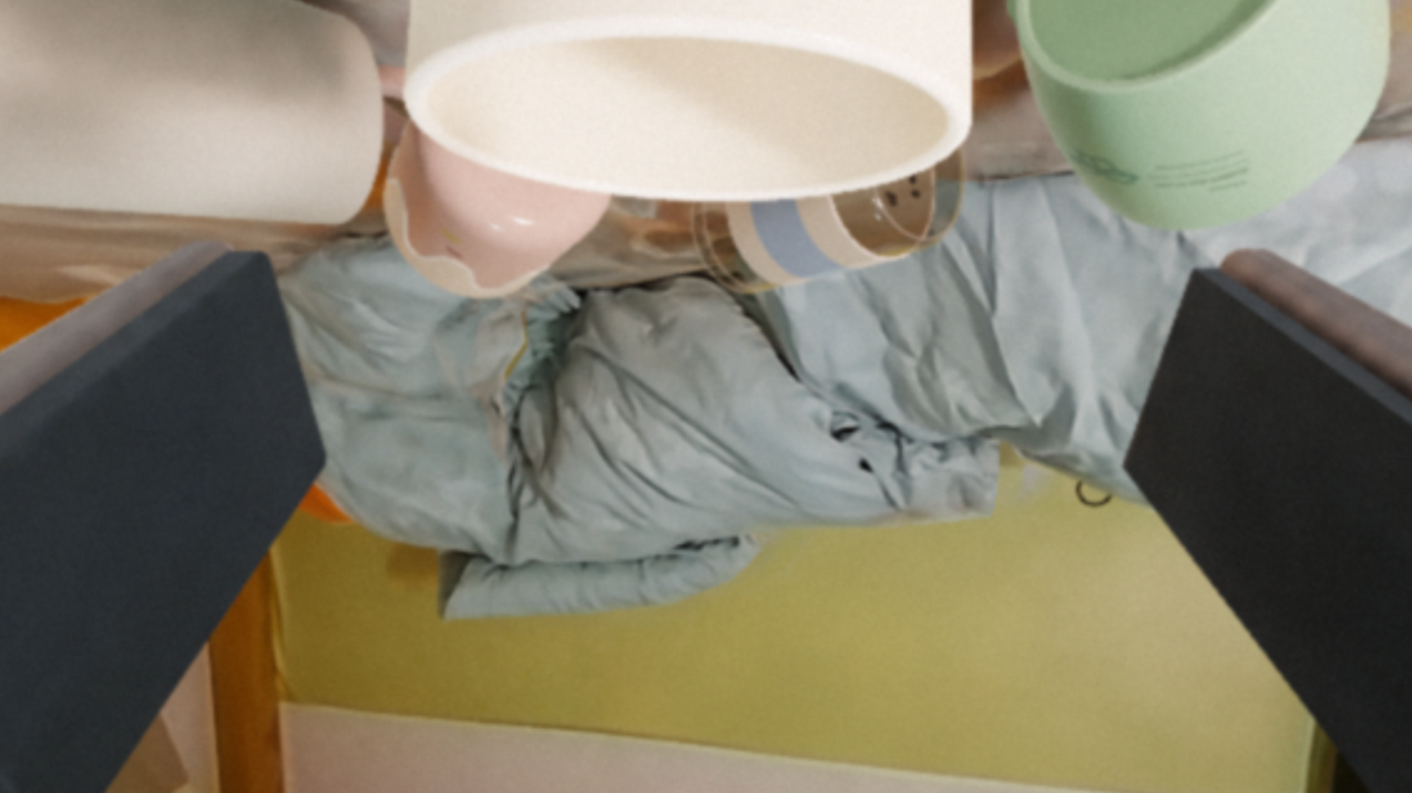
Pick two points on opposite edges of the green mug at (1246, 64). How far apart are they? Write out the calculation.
True size ≈ 10.4 cm
Endpoints: (1024, 64), (1389, 64)
Size in the image = 1389 - 1024 = 365 px
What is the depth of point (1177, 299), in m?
0.455
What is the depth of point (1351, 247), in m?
0.400
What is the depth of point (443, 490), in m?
0.906
